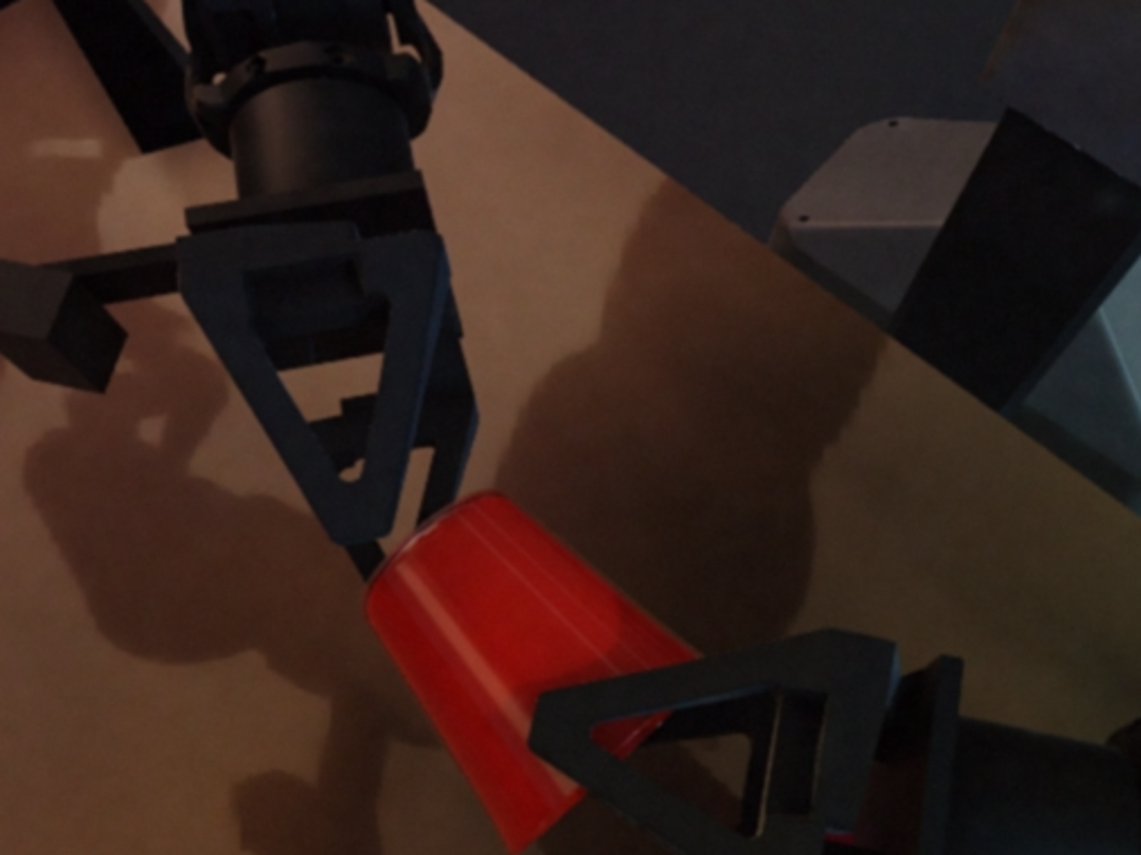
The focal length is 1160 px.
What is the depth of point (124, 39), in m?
0.628
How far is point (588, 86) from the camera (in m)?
1.723
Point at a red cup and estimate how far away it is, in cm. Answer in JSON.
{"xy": [478, 640], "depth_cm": 30.1}
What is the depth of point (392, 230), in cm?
34.1
